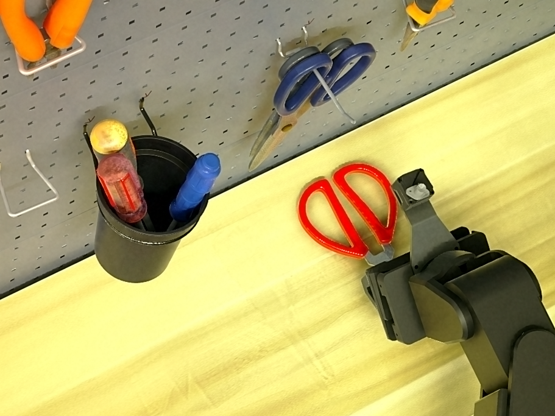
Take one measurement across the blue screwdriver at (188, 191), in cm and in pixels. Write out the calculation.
Real size ≈ 1.8 cm
Endpoints: (180, 187), (202, 199)
Size in the image = √((202 - 180)² + (199 - 187)²) = 25 px
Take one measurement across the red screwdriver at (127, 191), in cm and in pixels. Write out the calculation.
Real size ≈ 2.7 cm
Endpoints: (109, 200), (141, 185)
Size in the image = √((141 - 109)² + (200 - 185)²) = 35 px
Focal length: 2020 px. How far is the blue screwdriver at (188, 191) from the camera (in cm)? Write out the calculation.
Depth = focal length × real size / size in the image = 2020 × 1.8 / 25 = 145.4 cm
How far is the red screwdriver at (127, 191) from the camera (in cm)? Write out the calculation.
Depth = focal length × real size / size in the image = 2020 × 2.7 / 35 = 155.8 cm
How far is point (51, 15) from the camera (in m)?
1.262
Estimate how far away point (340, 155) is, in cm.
184.3
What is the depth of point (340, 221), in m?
1.811
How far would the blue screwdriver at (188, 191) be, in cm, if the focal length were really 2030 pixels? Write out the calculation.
Depth = focal length × real size / size in the image = 2030 × 1.8 / 25 = 146.2 cm
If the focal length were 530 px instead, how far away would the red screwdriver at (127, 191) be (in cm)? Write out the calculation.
Depth = focal length × real size / size in the image = 530 × 2.7 / 35 = 40.9 cm
